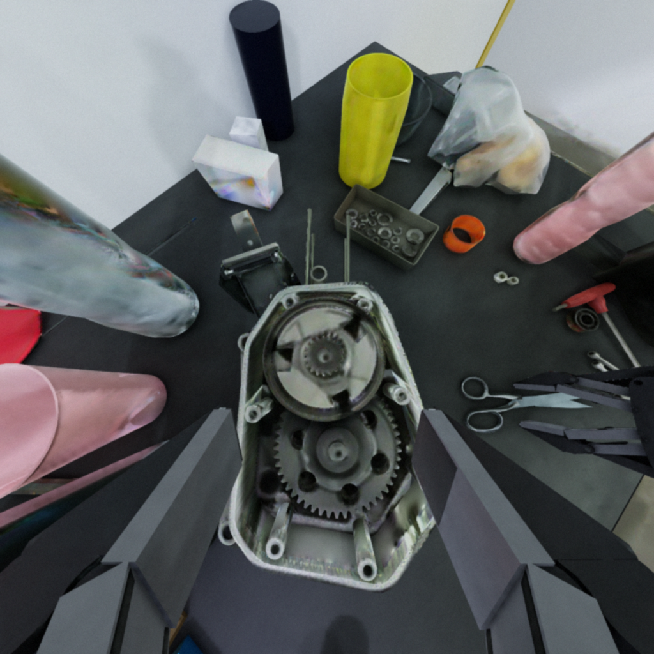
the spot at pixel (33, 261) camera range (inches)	4.9
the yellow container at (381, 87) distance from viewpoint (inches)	10.5
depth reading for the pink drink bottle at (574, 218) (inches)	9.5
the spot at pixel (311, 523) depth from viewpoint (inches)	5.7
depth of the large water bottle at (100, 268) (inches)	6.2
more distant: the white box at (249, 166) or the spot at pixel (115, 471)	white box at (249, 166)
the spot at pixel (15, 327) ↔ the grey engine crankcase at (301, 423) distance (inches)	17.1
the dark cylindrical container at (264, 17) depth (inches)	10.0
